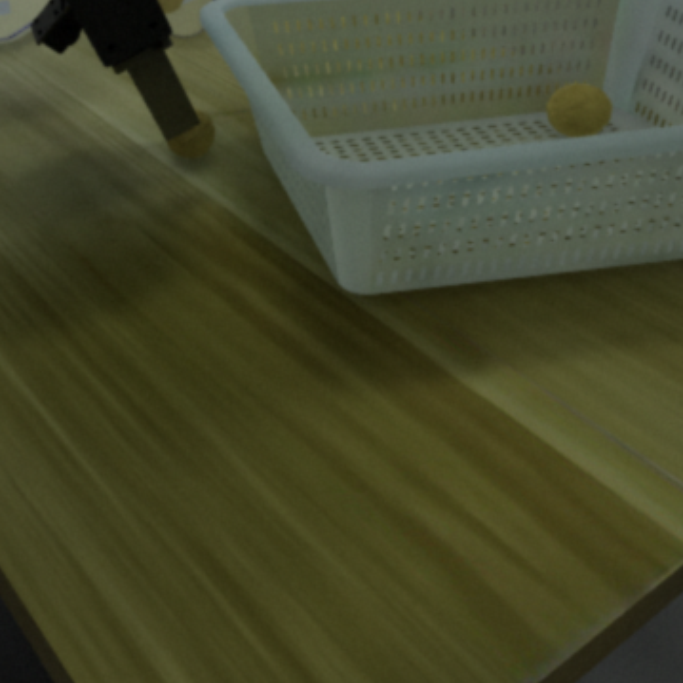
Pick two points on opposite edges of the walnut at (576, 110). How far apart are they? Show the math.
Actual size ≈ 4.5 cm
Endpoints: (546, 110), (612, 110)
Size in pixels = 612 - 546 = 66 px
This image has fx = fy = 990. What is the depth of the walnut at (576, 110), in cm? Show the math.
Distance = focal length × actual size / size in pixels = 990 × 4.5 / 66 = 67.5 cm
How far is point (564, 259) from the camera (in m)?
0.578
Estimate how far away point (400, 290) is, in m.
0.553
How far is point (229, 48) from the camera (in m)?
0.609
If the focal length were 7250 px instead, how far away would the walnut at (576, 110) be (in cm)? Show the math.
Distance = focal length × actual size / size in pixels = 7250 × 4.5 / 66 = 494.3 cm
